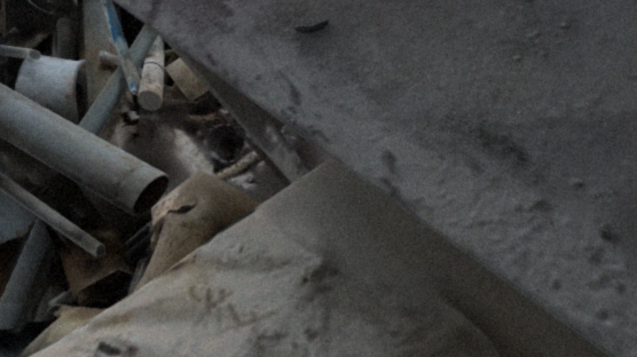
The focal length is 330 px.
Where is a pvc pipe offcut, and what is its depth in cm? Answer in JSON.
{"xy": [109, 182], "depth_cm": 63.7}
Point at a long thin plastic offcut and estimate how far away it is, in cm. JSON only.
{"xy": [9, 187], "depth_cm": 61.7}
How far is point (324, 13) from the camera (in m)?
0.195
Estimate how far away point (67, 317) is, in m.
0.551
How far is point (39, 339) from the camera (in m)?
0.539
